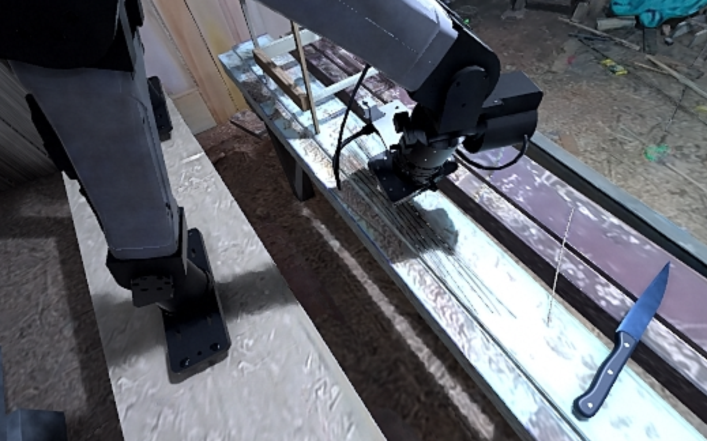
Prompt: Which of these is closer to the viewer: the black handled knife at (595, 398) or the point at (529, 247)?
Response: the black handled knife at (595, 398)

Prompt: What's the distance from my viewpoint to the point at (511, 308)?
Response: 40.6 cm

Prompt: What's the camera's distance to the point at (500, 162)?
Response: 53.3 cm

Prompt: Which has the larger depth value, the point at (232, 365) or the point at (104, 36)?
Response: the point at (232, 365)

